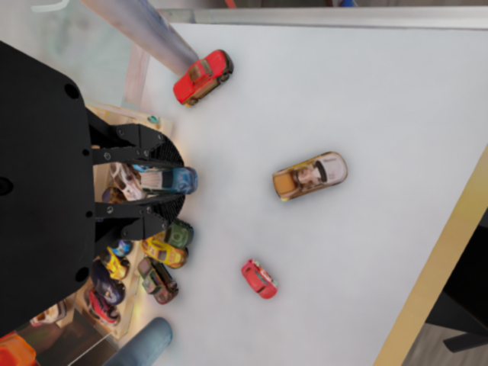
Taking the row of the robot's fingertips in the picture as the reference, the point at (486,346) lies below it.
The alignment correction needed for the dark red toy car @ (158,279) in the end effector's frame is 3 centimetres to the left and 13 centimetres down.
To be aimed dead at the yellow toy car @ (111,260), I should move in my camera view down.
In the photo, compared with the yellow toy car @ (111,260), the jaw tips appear higher.
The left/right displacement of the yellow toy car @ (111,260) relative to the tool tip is 10 centimetres to the left.
